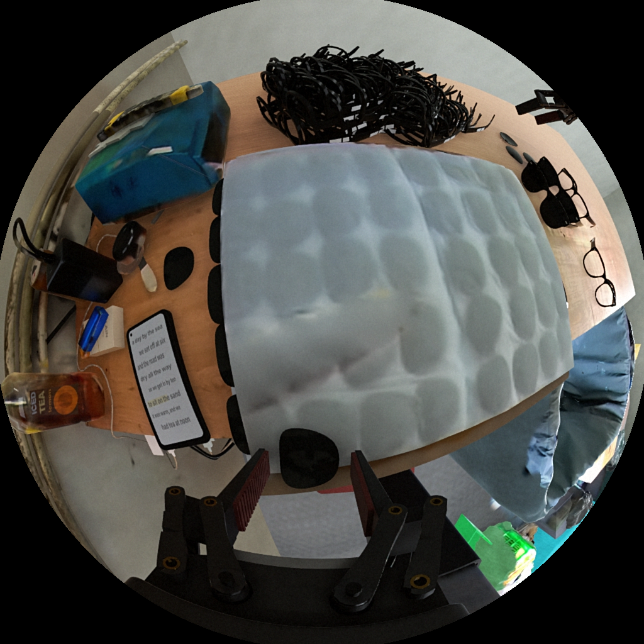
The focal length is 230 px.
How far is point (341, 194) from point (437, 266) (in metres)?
0.106

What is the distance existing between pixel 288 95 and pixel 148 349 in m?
0.359

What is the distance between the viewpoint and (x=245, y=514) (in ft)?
0.269

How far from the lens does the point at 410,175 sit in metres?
0.184

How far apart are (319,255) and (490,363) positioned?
0.177 metres

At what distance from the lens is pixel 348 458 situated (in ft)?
0.502

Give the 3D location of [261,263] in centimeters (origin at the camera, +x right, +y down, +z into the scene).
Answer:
(-4.8, -4.7, 17.3)

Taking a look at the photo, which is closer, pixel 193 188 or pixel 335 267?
pixel 335 267

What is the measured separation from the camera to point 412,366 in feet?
0.531

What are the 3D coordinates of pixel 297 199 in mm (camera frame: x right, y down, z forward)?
(-22, -109, 180)

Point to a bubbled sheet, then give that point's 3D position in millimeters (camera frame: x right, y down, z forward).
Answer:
(410,321), at (68, -1, 166)

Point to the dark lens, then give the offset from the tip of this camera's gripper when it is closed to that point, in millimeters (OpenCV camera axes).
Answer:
(317,466), offset (5, 4, 0)

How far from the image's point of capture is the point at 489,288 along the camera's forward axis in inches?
6.68

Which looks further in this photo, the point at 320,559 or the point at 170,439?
the point at 170,439

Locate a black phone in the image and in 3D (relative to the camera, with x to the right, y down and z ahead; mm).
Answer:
(187, 429), at (-153, 122, 205)

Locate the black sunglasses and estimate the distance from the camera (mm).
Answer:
(531, 178), 232 mm

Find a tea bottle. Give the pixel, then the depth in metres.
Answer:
(78, 388), 0.165 metres

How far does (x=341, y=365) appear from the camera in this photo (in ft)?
0.530

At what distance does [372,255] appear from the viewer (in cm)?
17.2

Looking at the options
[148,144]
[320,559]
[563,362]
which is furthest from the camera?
[563,362]

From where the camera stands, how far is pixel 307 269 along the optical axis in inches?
6.78
